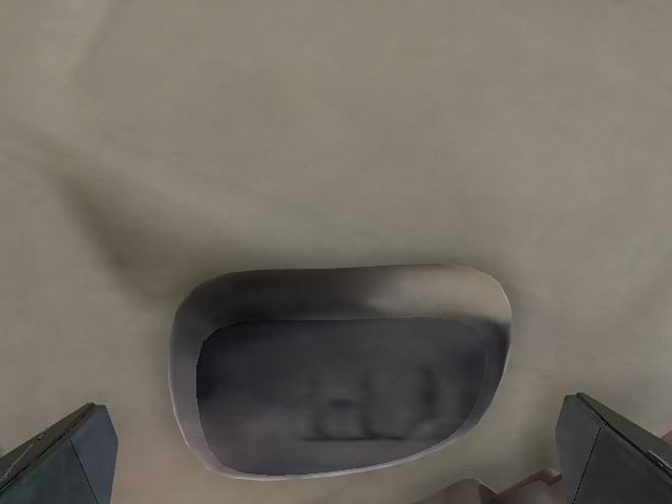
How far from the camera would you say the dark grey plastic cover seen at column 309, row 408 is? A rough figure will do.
16 centimeters.

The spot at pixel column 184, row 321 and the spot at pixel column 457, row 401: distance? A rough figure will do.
5 centimeters.

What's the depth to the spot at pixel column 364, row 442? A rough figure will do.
16 centimeters.

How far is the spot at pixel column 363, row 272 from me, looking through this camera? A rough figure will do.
15 centimeters.

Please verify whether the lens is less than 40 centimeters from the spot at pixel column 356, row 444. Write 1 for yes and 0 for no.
1

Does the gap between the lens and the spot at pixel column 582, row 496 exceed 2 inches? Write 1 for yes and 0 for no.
1

